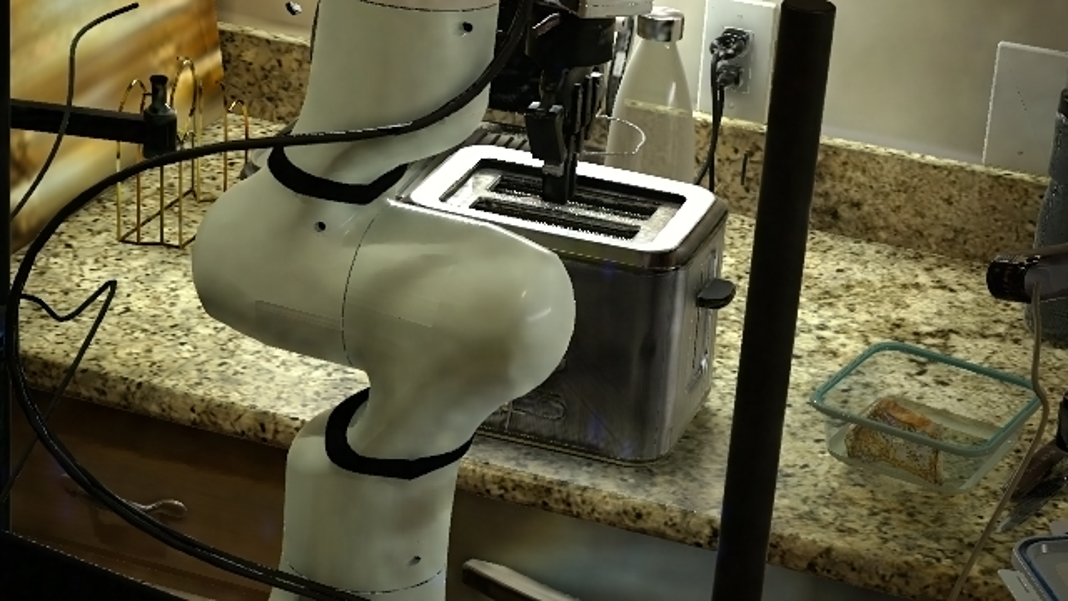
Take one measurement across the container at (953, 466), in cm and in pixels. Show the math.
True span ≈ 17.2 cm
Edge pixels: (819, 386), (1014, 444)
Span in pixels = √((1014 - 819)² + (444 - 386)²) = 203 px
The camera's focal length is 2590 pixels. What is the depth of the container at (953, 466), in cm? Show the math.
Distance from the camera = focal length · true span / span in pixels = 2590 · 17.2 / 203 = 219.4 cm
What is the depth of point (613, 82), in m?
2.580
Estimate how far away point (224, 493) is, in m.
2.291
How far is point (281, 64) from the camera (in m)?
2.819
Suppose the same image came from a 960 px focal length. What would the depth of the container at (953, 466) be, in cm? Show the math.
Distance from the camera = focal length · true span / span in pixels = 960 · 17.2 / 203 = 81.3 cm
